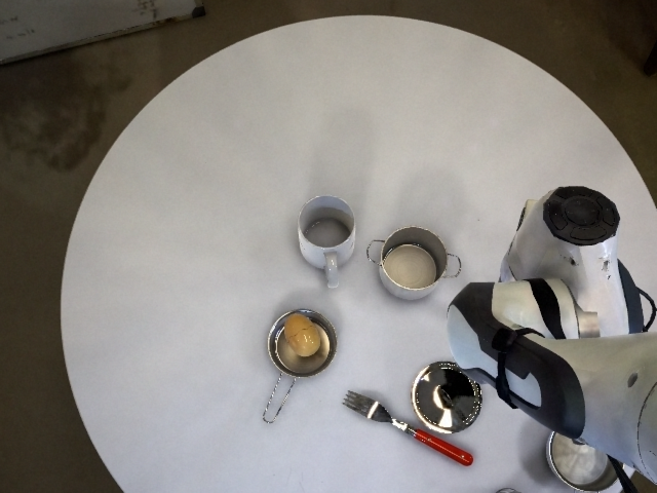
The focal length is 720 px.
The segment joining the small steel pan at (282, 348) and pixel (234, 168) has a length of 0.295 meters.
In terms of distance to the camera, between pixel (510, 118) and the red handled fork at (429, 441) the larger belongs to pixel (510, 118).
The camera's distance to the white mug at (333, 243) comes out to 1.089 meters.
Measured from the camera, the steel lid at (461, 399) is 1.019 meters away.
